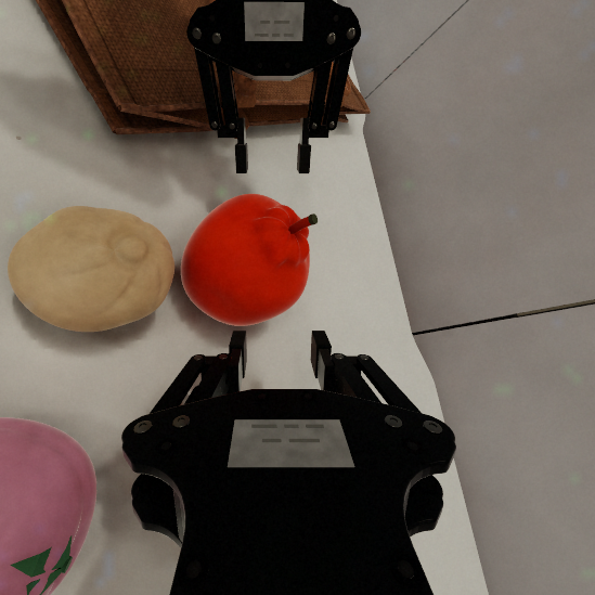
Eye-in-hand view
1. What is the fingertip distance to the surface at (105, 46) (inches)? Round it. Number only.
8
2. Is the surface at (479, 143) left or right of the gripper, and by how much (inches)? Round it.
right 9
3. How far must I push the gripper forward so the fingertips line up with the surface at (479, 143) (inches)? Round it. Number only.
9
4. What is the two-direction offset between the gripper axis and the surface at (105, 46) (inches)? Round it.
left 4; up 7
